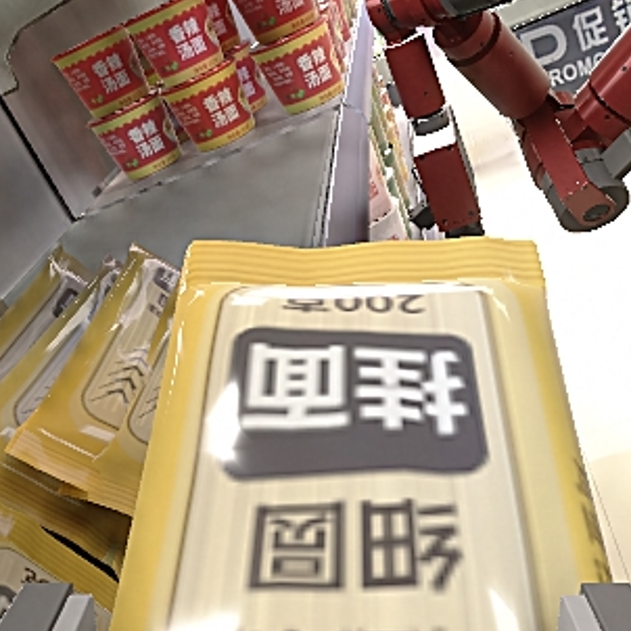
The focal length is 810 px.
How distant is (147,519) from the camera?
13.1 centimetres

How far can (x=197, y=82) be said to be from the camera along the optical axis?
1.028 m

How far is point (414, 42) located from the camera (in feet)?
2.500

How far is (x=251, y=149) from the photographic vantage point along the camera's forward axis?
3.234 feet

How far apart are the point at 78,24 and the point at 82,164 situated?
300 millimetres

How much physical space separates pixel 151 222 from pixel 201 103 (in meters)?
0.243

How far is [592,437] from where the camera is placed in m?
1.925

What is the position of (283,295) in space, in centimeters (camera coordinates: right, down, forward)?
(-0.6, -0.4, 16.4)

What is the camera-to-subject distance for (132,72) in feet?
3.542

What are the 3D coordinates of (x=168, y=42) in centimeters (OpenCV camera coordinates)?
(-18.5, -34.4, 101.0)

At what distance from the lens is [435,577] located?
0.378 ft

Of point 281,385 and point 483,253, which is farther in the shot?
point 483,253

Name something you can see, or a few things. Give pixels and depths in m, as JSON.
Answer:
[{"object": "yellow packet", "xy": [124, 326], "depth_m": 0.382}, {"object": "red noodle tub", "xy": [113, 88], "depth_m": 1.069}]

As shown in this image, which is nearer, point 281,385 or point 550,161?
point 281,385

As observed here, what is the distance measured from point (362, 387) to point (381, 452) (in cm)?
1.4

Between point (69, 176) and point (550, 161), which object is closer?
point (550, 161)

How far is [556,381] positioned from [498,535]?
0.127ft

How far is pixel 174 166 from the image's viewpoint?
110.8cm
